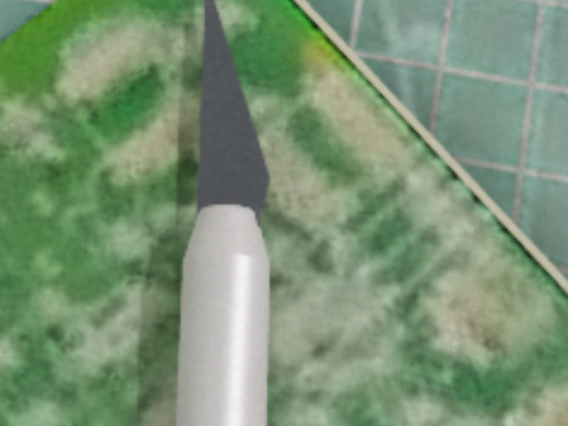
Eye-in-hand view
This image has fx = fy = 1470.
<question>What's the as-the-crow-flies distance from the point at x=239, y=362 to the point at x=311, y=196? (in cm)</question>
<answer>2.0</answer>
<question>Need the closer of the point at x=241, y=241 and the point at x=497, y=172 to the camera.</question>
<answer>point at x=241, y=241</answer>
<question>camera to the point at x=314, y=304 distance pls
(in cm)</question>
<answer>13.9</answer>
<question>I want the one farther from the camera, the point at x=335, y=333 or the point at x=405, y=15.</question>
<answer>point at x=405, y=15</answer>
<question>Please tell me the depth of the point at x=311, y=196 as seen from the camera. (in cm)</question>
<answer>14.1</answer>
